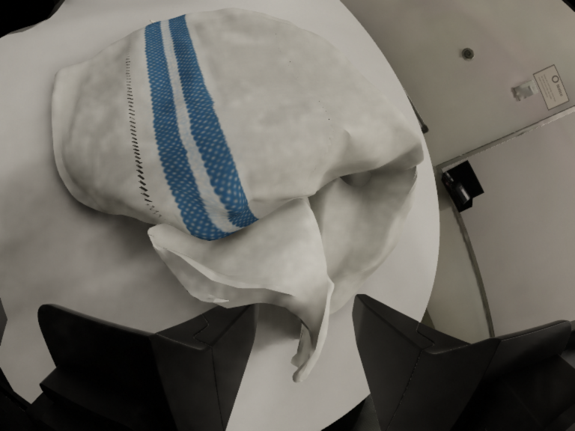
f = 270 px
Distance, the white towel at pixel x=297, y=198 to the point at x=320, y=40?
Roughly 8.2 cm in a straight line.
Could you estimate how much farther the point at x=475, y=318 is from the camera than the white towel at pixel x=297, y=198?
It's 132.4 cm deeper.
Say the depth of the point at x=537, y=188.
Roughly 92.1 cm.
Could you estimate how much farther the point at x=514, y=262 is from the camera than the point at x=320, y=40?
Just about 102.5 cm.
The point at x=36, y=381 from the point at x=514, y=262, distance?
Looks like 180.0 cm.
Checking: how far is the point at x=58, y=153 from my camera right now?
Approximately 9.8 cm.
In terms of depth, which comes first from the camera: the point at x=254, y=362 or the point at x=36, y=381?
The point at x=36, y=381 is closer.
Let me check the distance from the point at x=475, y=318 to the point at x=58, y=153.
The distance is about 210.8 cm.
